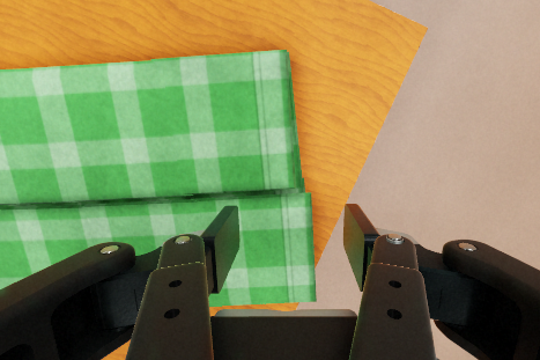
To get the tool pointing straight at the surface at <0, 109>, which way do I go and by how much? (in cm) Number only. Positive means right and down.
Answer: [-16.3, -5.5]
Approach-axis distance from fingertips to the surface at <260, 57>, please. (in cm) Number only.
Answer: 3.2
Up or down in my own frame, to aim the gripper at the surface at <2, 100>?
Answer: up
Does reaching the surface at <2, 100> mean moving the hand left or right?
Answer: left
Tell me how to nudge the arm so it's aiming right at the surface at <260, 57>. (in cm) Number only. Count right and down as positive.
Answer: [-1.7, -8.2]
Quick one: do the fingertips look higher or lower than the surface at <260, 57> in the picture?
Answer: lower
